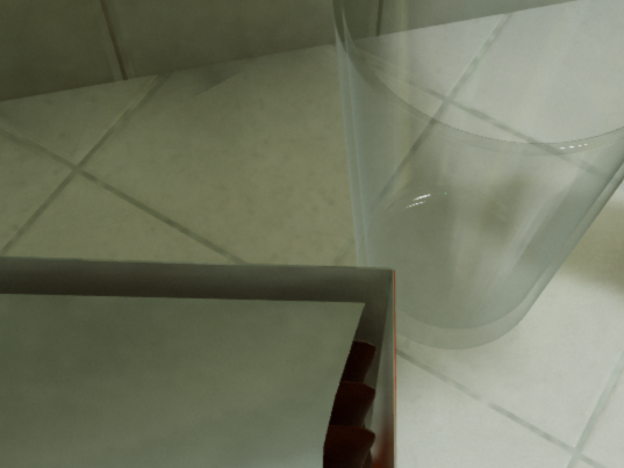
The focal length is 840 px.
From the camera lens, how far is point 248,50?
36.3 centimetres

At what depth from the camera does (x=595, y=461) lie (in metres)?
0.28

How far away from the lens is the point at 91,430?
16.5 cm

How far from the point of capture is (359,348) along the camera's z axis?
0.598 feet

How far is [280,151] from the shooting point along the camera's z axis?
1.123 ft

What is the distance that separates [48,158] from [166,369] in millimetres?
199

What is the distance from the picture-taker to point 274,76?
0.36 meters

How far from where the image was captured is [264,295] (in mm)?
182

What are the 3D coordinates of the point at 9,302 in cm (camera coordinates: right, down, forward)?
(-6.1, 1.4, 17.3)

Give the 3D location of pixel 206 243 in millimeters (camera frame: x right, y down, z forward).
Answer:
(-40, 4, 322)

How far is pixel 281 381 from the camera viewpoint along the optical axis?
16.6 centimetres

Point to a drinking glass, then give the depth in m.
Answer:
[504, 21], 0.255 m
